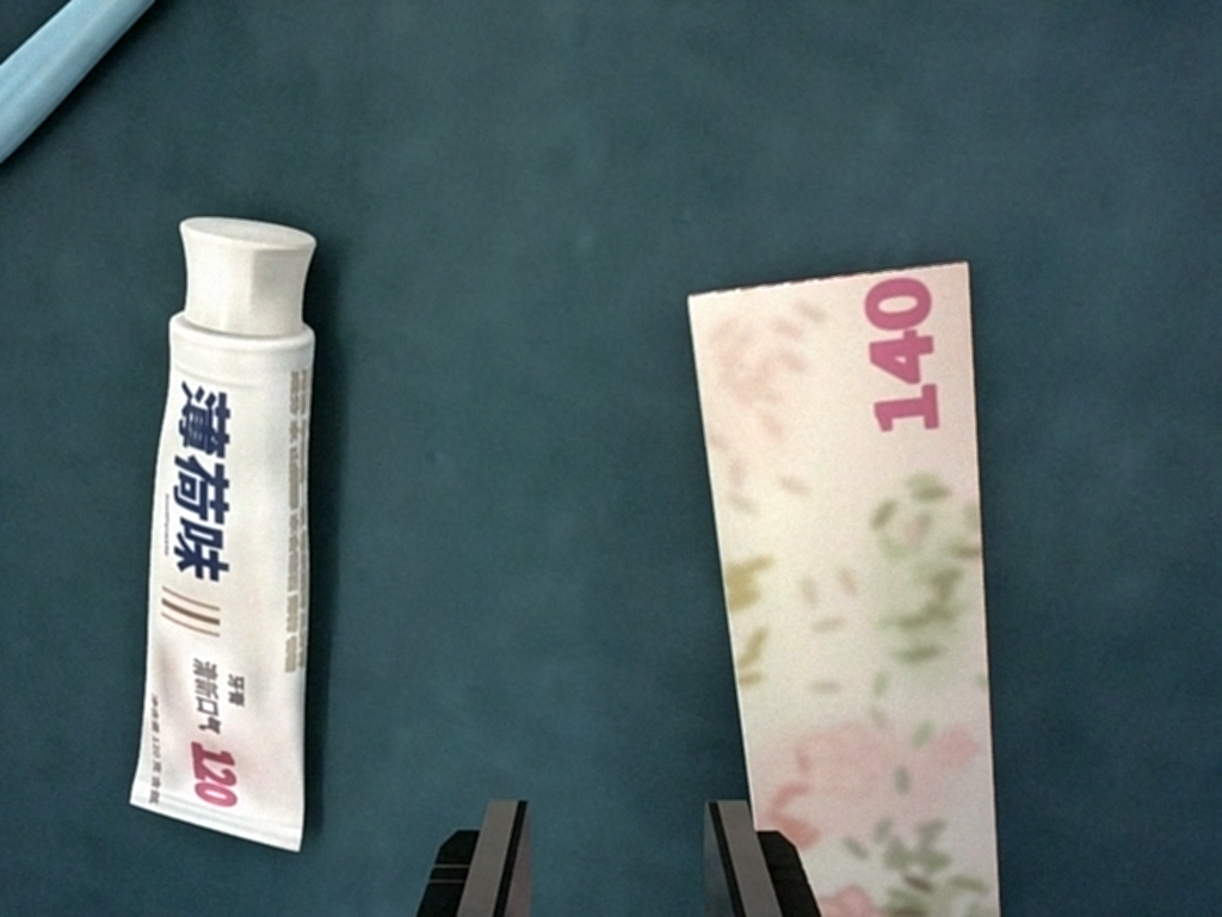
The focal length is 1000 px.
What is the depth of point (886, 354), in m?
0.218
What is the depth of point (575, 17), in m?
0.238
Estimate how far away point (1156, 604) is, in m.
0.256
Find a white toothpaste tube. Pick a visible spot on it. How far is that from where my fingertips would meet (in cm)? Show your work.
Where the fingertips would meet: pixel (617, 870), depth ≈ 16.8 cm
White toothpaste tube: pixel (230, 493), depth ≈ 24.8 cm
Ahead = object depth - fingertip depth = 24.8 - 16.8 = 8.0 cm
Right of the fingertips ≈ -9.6 cm
Down from the fingertips ≈ -6.1 cm
Straight-line distance = √(ahead² + right² + down²) = √(8.0² + (-9.6)² + (-6.1)²) = 13.9 cm
